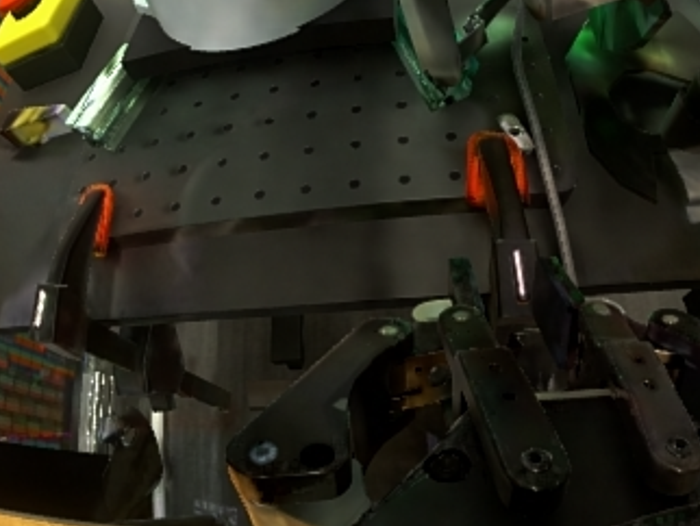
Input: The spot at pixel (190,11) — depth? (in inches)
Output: Approximately 10.0 inches.
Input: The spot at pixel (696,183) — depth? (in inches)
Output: Approximately 9.0 inches.
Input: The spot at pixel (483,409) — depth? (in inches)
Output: Approximately 3.4 inches.
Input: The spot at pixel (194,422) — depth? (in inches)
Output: Approximately 43.8 inches.
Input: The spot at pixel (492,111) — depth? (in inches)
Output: Approximately 10.5 inches.
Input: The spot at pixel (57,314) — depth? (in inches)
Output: Approximately 9.0 inches.
